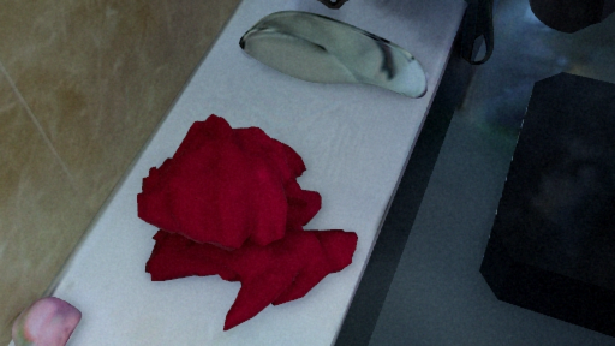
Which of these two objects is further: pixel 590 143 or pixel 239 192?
pixel 590 143

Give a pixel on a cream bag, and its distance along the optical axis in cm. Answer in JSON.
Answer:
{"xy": [386, 64], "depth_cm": 110.6}

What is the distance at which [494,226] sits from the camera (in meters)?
1.54

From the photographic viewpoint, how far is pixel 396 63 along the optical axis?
3.643ft

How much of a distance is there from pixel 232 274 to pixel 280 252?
0.09m

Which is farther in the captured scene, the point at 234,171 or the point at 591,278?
the point at 591,278

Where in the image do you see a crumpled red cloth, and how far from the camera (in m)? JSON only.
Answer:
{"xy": [270, 270], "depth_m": 0.858}

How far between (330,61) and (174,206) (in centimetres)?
39.0

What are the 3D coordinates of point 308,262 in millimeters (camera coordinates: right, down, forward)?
(1, 119, 890)

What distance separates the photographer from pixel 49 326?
34.51 inches

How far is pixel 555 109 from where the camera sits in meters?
1.72

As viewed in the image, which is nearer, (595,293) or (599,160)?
(595,293)

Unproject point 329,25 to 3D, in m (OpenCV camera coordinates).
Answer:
(0.035, -0.232, 1.055)

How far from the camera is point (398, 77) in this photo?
1.10m

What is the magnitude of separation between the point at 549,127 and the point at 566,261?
0.38 m

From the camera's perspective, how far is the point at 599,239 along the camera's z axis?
1.50m

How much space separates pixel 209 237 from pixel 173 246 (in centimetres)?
10.0

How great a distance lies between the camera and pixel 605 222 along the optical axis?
1.52 meters

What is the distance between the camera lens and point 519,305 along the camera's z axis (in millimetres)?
1639
